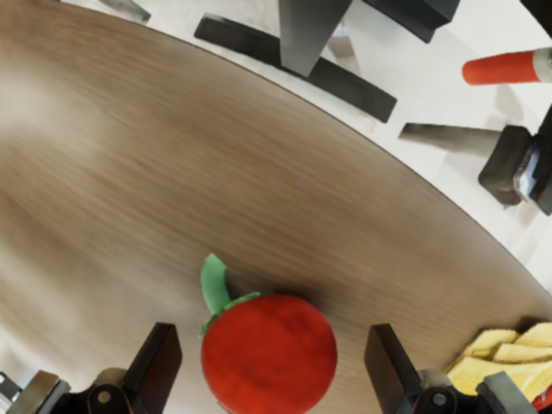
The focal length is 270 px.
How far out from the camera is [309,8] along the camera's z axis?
0.233 meters

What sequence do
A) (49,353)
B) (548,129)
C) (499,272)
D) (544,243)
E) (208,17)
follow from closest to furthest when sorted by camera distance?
1. (548,129)
2. (499,272)
3. (49,353)
4. (208,17)
5. (544,243)

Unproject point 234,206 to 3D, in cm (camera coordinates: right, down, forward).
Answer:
(-1.5, 0.0, 9.9)

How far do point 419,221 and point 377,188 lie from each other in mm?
25

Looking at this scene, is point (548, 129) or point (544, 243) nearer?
point (548, 129)

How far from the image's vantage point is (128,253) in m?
0.107

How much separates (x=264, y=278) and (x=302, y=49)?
42.4 cm

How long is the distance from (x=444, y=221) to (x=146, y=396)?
5.05 inches

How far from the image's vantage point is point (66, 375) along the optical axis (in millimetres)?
154

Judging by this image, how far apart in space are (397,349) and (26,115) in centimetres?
18.7

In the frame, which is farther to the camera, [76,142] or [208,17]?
[208,17]

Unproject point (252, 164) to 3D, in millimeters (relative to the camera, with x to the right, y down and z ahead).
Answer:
(-8, -15, 94)

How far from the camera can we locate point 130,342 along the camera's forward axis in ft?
0.418

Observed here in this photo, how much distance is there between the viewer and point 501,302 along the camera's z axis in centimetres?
11.5

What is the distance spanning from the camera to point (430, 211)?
9.8cm

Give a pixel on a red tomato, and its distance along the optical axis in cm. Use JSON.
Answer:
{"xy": [283, 359], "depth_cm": 7.1}

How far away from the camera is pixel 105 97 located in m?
0.085

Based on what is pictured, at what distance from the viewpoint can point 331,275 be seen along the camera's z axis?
10.8 cm
